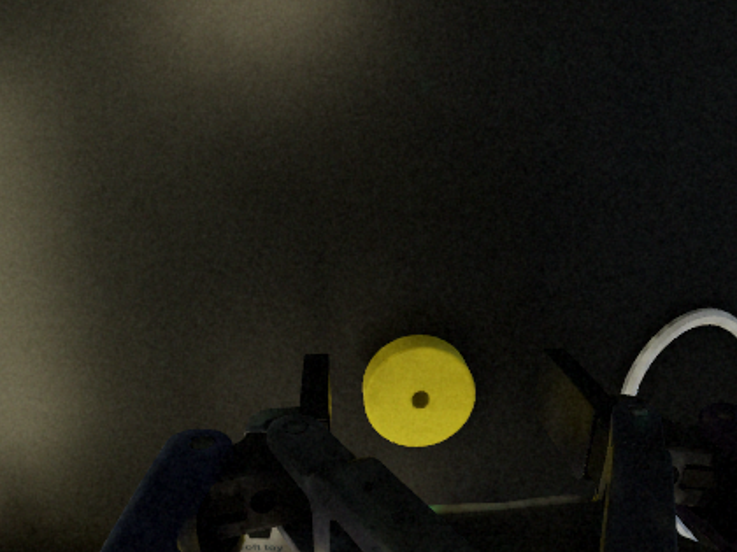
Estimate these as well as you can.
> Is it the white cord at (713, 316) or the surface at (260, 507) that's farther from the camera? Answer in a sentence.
The white cord at (713, 316) is deeper.
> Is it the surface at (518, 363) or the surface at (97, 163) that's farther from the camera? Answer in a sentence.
The surface at (518, 363) is deeper.
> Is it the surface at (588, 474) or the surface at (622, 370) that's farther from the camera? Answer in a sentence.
The surface at (622, 370) is deeper.
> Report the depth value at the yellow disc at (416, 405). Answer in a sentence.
It's 0.177m away.
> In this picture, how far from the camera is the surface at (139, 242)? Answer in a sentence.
It's roughly 0.169m from the lens.
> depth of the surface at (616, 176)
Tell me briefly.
Roughly 0.173m from the viewpoint.
